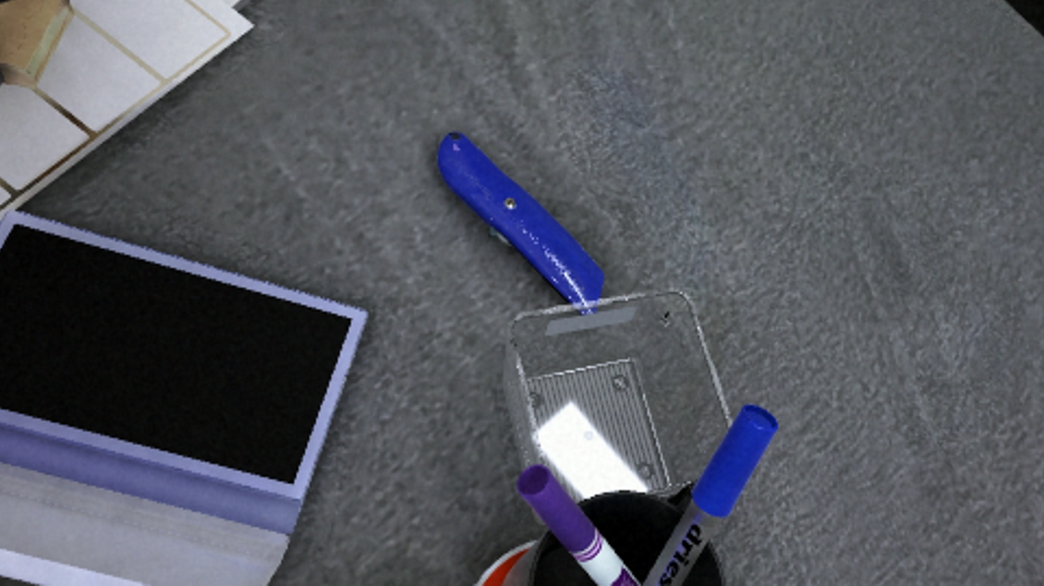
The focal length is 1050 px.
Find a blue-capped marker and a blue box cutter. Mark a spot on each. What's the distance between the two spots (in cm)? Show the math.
Blue-capped marker: at (705, 523), depth ~ 42.1 cm
Blue box cutter: at (504, 203), depth ~ 62.0 cm
Difference in the image plane ~ 16.3 cm
Depth difference = 62.0 - 42.1 = 19.9 cm
Distance = sqrt(difference in the image plane**2 + depth difference**2) = sqrt(16.3**2 + 19.9**2) = 25.7 cm
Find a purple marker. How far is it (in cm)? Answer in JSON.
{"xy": [604, 574], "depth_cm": 43.2}
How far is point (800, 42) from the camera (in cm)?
76.4
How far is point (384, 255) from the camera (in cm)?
60.1
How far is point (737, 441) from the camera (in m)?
0.41
